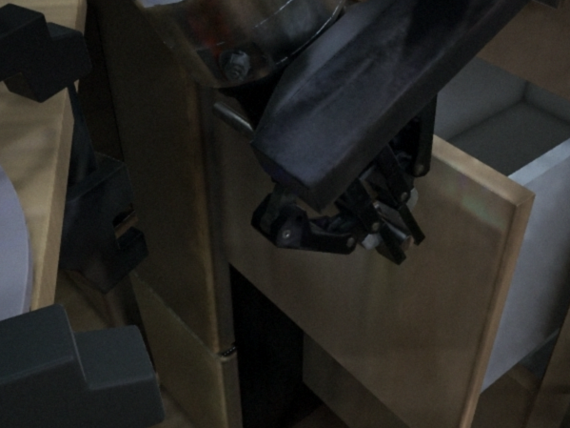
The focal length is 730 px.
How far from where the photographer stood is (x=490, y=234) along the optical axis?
43.6 centimetres

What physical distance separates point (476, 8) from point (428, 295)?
267mm

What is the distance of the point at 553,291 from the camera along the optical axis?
1.956 feet

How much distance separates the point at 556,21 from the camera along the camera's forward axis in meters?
0.469

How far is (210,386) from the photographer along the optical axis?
921mm

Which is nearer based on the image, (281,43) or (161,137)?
(281,43)

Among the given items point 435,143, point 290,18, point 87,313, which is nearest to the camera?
point 290,18

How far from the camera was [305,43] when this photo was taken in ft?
1.020

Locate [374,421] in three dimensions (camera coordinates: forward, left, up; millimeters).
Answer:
(904, -112, -260)

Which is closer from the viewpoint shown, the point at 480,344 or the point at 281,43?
the point at 281,43

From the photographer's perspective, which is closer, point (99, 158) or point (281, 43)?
point (281, 43)

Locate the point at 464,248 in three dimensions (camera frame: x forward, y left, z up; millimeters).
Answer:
(460, -115, -22)

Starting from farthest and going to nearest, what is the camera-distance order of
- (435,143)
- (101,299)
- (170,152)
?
(101,299) → (170,152) → (435,143)

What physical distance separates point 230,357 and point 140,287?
176 mm

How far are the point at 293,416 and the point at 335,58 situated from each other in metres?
0.865

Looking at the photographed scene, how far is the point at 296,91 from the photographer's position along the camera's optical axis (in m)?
0.287

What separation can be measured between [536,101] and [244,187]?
46.6cm

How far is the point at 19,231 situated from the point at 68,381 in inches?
3.14

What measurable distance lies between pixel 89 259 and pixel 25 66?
0.100 meters

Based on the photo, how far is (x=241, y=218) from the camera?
69.8 centimetres

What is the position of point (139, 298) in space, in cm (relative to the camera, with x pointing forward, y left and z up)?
(100.0, 20.0, -11.6)

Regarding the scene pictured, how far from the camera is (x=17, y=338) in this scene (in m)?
0.160

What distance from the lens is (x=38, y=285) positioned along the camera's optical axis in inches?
8.48
